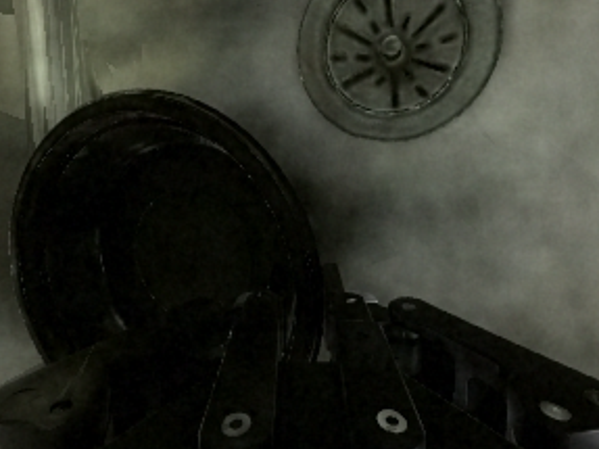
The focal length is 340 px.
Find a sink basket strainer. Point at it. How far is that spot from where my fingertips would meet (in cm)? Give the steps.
Where the fingertips would meet: pixel (305, 287), depth: about 15.7 cm
Sink basket strainer: pixel (418, 21), depth: about 20.3 cm
Ahead = object depth - fingertip depth = 20.3 - 15.7 = 4.6 cm
Right of the fingertips: about 6.9 cm
Down from the fingertips: about -14.7 cm
Total distance = sqrt(ahead^2 + right^2 + down^2) = sqrt(4.6^2 + 6.9^2 + (-14.7)^2) = 16.9 cm
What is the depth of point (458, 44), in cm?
19.3
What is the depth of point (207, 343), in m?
0.102
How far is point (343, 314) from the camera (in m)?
0.101
